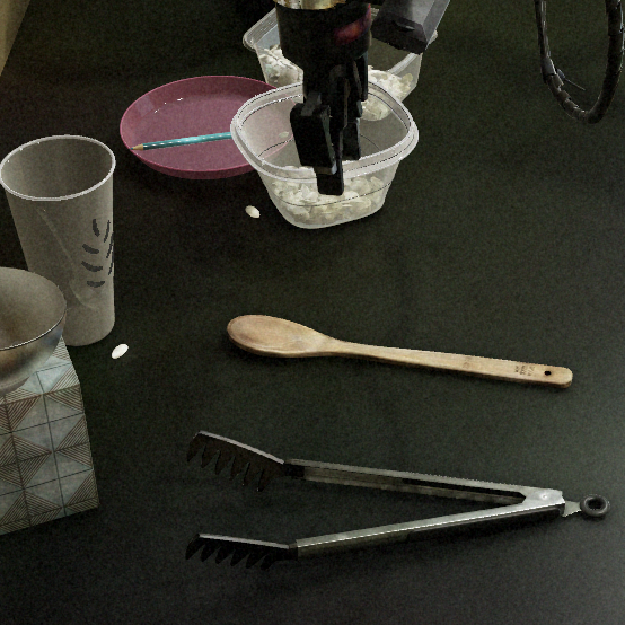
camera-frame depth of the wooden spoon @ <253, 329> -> 4.9 feet
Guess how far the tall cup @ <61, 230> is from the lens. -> 4.6 feet
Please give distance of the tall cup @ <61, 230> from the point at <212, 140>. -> 1.2 feet
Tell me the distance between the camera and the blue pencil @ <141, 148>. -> 5.6 feet
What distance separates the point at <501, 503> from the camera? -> 4.3 feet
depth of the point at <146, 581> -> 4.2 feet
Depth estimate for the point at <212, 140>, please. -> 5.7 feet
